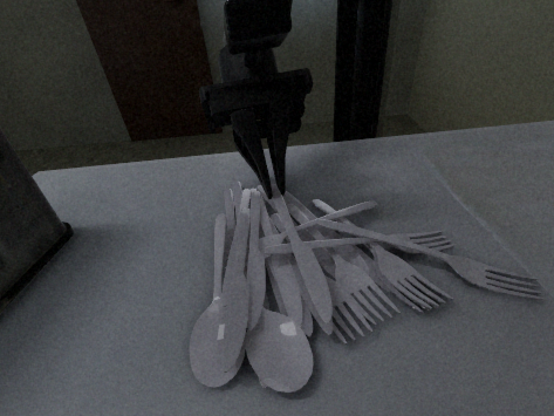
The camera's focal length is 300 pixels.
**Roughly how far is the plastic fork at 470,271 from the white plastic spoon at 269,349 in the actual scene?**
Just about 15.0 centimeters.

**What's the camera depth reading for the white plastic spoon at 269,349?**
It's 17.5 centimeters away.

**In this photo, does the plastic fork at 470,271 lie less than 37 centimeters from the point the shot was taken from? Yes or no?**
Yes

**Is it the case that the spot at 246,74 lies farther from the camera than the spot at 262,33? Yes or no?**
Yes

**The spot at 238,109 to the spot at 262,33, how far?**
Around 7.2 centimeters.

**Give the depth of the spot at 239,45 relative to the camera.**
The camera is 20.8 centimeters from the spot at 239,45.

